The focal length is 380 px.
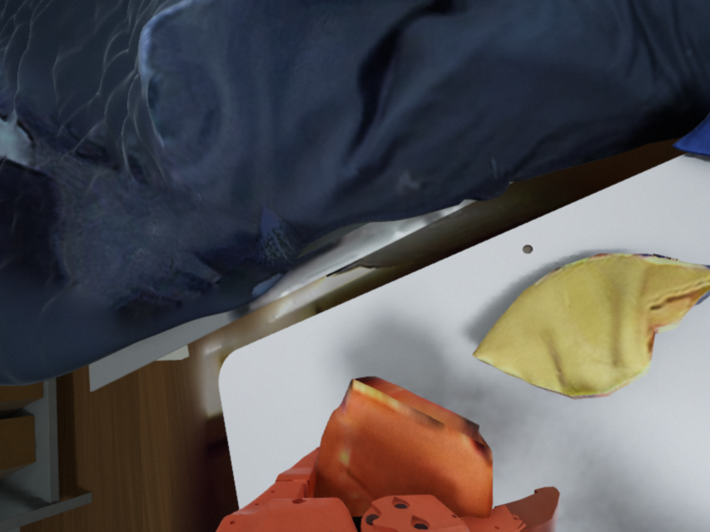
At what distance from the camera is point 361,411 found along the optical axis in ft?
0.488

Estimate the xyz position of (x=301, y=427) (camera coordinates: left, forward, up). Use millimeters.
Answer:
(47, 338, -144)

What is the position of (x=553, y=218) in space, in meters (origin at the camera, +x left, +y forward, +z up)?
(-0.151, 0.284, 0.036)

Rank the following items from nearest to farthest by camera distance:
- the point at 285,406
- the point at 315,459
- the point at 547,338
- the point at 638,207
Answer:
the point at 315,459 → the point at 547,338 → the point at 638,207 → the point at 285,406

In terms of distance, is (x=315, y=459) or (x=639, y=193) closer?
(x=315, y=459)

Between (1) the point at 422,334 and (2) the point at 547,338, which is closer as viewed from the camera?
(2) the point at 547,338

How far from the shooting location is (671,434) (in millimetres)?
230

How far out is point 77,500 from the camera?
1205 mm

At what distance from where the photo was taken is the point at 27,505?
3.933 feet

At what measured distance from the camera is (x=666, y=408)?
23.3 centimetres

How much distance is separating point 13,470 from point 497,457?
1.599 meters

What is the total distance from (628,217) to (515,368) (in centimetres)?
14.4

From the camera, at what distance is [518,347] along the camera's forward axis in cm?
21.9

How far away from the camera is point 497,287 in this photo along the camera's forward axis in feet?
0.956

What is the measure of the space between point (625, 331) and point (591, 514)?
5.23 inches

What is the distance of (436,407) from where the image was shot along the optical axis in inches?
6.53
